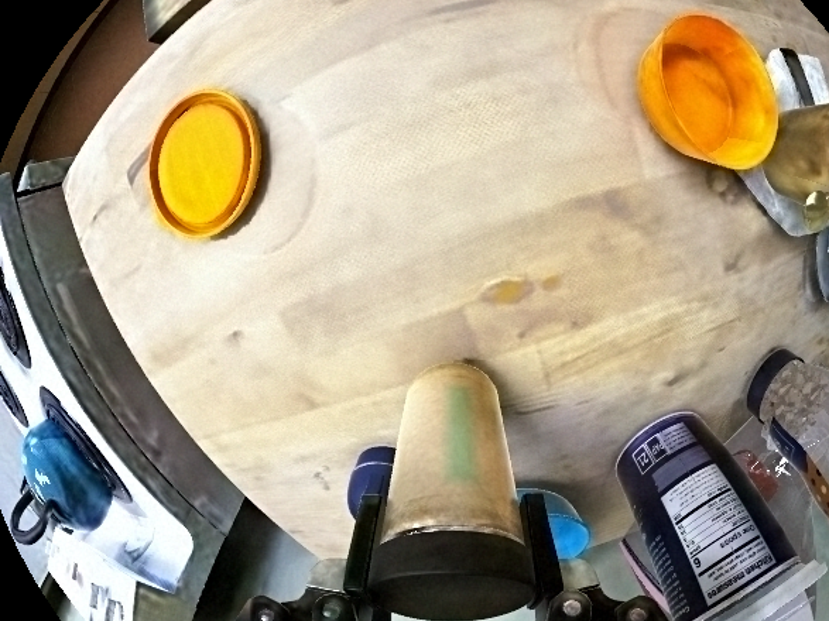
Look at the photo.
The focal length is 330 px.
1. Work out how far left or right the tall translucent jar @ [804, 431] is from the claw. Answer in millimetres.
231 mm right
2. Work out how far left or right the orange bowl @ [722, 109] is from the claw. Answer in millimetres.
143 mm right
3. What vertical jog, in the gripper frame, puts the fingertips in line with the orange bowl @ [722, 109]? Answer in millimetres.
163 mm up
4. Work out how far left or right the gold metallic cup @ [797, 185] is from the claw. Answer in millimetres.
182 mm right
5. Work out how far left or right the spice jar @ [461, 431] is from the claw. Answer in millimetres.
3 mm right
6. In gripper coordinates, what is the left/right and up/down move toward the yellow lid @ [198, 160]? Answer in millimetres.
129 mm left, 130 mm up
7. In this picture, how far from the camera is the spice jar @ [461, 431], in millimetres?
About 114 mm
